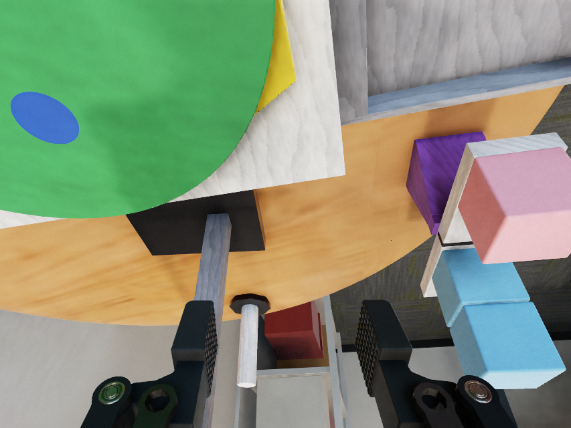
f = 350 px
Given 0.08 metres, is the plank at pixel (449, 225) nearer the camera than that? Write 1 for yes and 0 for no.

0

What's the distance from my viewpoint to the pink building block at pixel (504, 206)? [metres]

0.121 metres

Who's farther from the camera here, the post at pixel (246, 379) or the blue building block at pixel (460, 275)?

the post

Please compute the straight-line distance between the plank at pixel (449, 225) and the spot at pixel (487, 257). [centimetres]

3.5 centimetres

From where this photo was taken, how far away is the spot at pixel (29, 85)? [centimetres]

7.0 centimetres

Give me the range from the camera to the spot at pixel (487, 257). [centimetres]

13.6 centimetres

